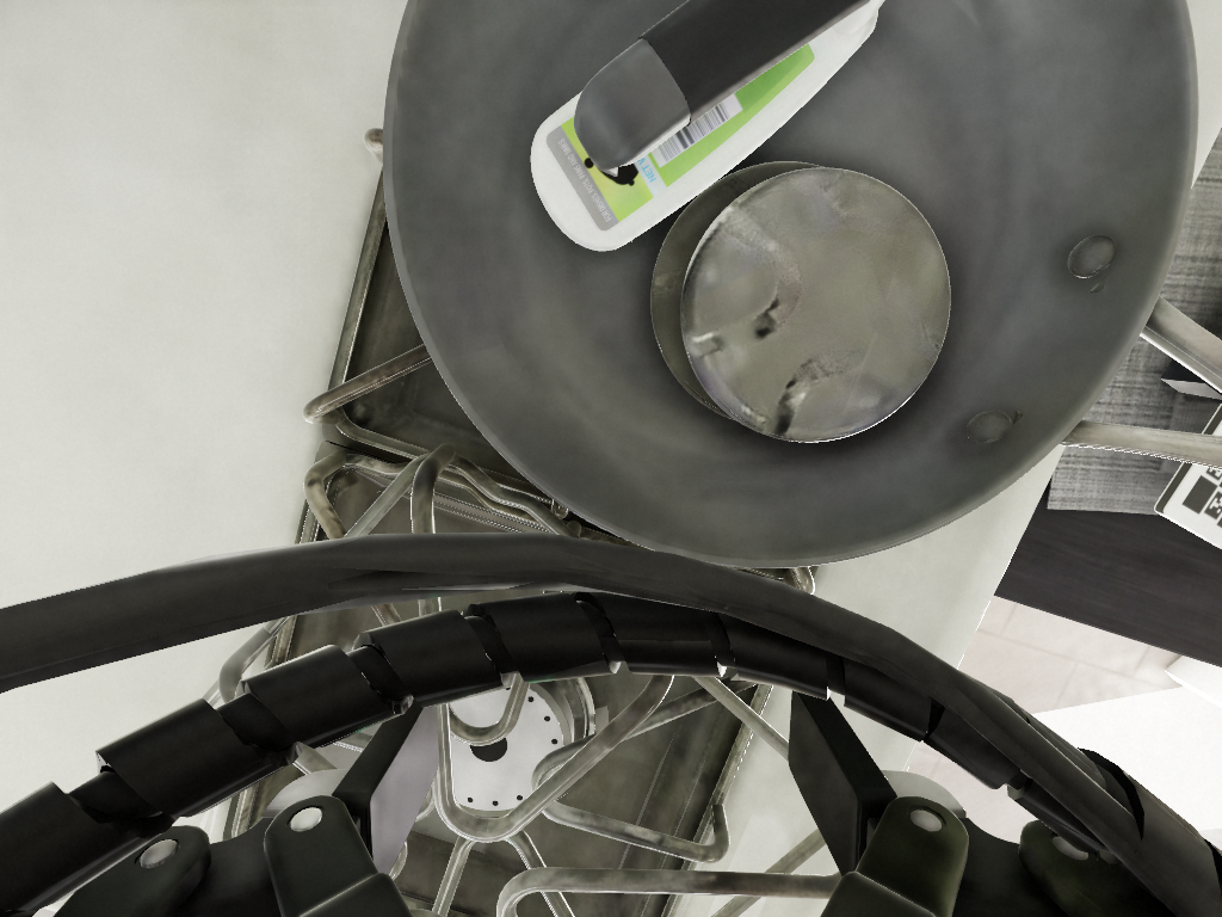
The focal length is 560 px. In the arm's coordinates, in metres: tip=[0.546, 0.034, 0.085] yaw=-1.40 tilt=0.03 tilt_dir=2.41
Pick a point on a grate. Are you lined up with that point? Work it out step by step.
Grate: at (742, 888)
Where the gripper would land: (617, 604)
Gap right in the picture ≈ 0.043 m
Gap up in the picture ≈ -0.087 m
Picture right, in the arm's axes = (cos(yaw), sin(yaw)) = (cos(-1.40), sin(-1.40)) = (0.170, -0.985)
Picture up, in the arm's axes = (-sin(yaw), cos(yaw)) = (0.985, 0.170)
Move = gap right × picture right + gap up × picture up = 0.043 × (0.170, -0.985) + (-0.087) × (0.985, 0.170) = (-0.078, -0.057) m
Goal = tip + move = (0.546, 0.034) + (-0.078, -0.057) = (0.468, -0.023) m
Length of the move = √((-0.078)² + (-0.057)²) = 0.097 m
Lined up (within 0.02 m)? 0.097 ≥ 0.02, so no
